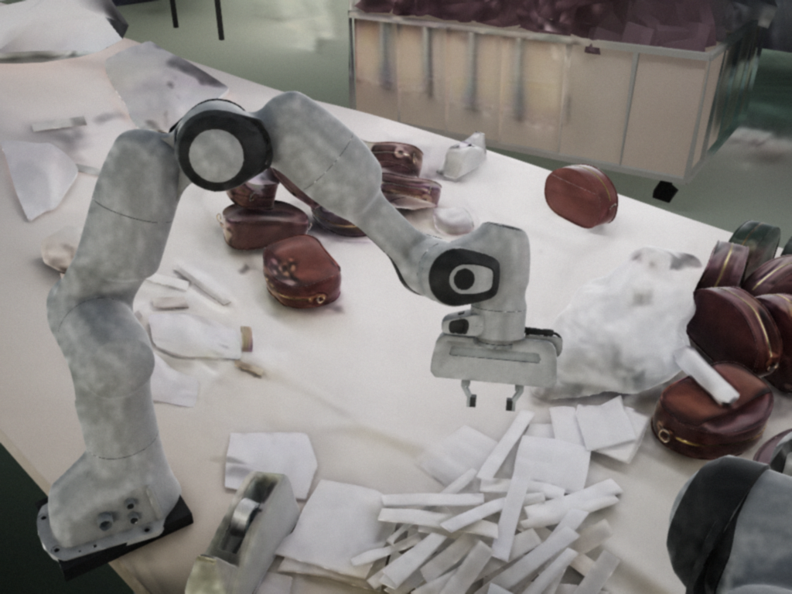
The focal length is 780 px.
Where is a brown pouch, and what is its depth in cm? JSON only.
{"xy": [726, 424], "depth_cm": 139.6}
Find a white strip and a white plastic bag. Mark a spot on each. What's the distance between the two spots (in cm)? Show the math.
White strip: at (516, 506), depth: about 122.9 cm
White plastic bag: at (646, 300), depth: about 159.0 cm
Offset in the image plane: about 45.2 cm
Depth offset = 159.0 - 122.9 = 36.1 cm
Distance = sqrt(offset in the image plane^2 + depth offset^2) = sqrt(45.2^2 + 36.1^2) = 57.8 cm
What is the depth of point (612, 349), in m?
1.553
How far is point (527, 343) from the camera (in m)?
1.227
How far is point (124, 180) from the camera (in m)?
1.019
